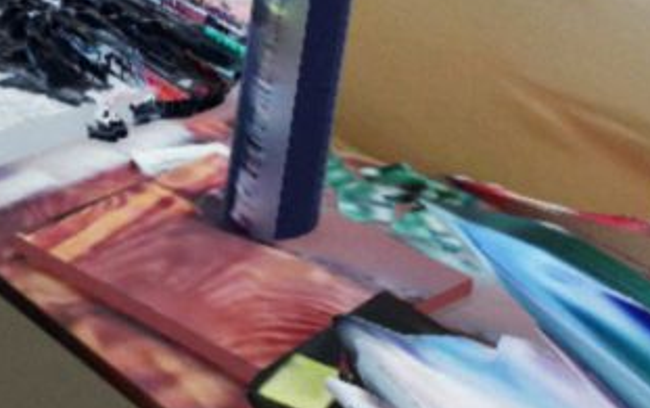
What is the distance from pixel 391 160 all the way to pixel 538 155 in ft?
0.459

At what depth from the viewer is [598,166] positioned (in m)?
1.414

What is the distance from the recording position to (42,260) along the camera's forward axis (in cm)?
130.0

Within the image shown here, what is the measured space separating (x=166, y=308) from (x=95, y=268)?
7.7cm

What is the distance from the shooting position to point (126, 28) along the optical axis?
1587 mm

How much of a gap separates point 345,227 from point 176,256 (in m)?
0.148

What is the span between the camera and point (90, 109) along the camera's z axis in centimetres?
149.2

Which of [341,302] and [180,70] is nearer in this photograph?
[341,302]

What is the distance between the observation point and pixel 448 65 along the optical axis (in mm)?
1433

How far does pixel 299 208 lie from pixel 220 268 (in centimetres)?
8.5

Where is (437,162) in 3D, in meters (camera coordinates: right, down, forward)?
(0.101, -0.037, 1.480)

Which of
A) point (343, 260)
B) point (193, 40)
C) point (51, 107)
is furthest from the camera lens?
point (193, 40)

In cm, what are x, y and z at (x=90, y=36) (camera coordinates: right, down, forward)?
(-21.7, -15.5, 155.5)

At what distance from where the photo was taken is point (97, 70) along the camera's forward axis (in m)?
1.530

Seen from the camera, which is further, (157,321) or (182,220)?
(182,220)

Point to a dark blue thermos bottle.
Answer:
[281,178]

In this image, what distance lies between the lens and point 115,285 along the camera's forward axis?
4.123 feet

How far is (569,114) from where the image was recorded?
1.404 metres
